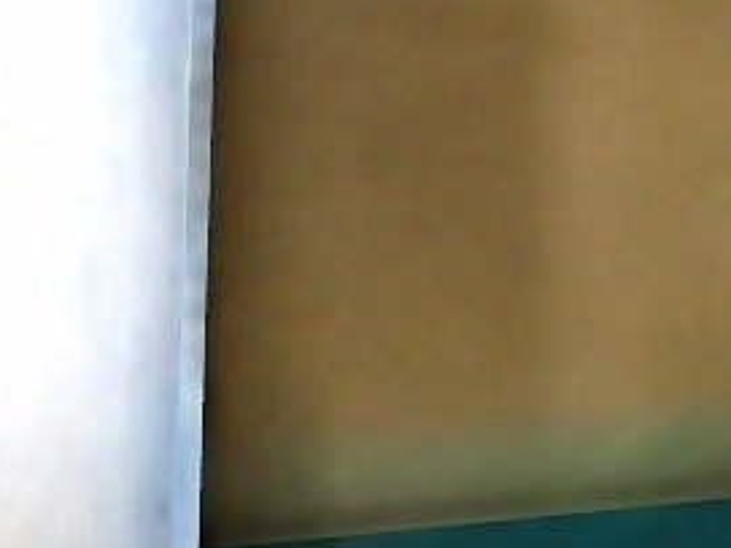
Find the depth of pixel <430, 214>. Give it in mm. Format: JSON
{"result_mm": 133}
Please give distance of pixel <209, 76> from pixel <702, 247>. Give it in mm. Format: JSON
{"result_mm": 50}
From the camera's point of view, which is nearer: pixel <702, 247> or pixel <209, 76>? Format: JSON
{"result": "pixel <209, 76>"}
camera to pixel <111, 430> distance pls
Give it in mm. Format: JSON
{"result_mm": 117}
What distance separates pixel <111, 430> from pixel <697, 344>? Give it in mm. Format: JSON
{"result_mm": 55}
Tell me how far into the scene pixel <414, 309> sits, measured from the camera. Give it in mm. Format: JSON
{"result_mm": 133}
